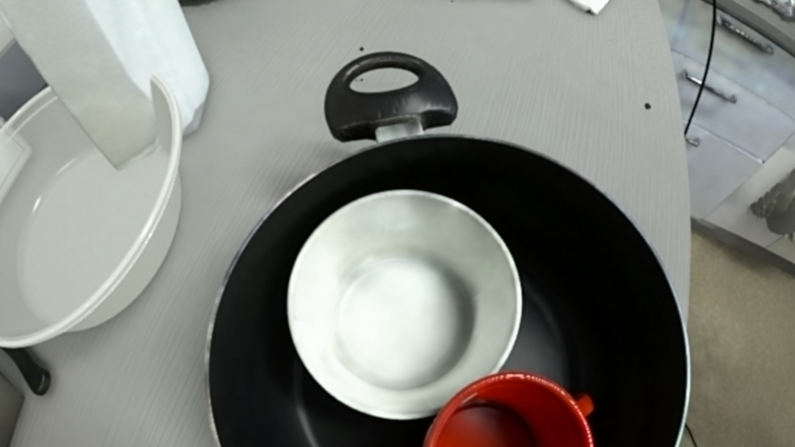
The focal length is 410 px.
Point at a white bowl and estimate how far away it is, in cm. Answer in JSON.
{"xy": [394, 327], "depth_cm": 27.6}
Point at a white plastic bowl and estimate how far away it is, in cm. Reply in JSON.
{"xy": [43, 209], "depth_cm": 33.7}
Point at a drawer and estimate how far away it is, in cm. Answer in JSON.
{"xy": [790, 80], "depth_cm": 61.1}
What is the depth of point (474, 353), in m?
0.24
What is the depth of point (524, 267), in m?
0.30
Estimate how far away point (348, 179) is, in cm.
23.7
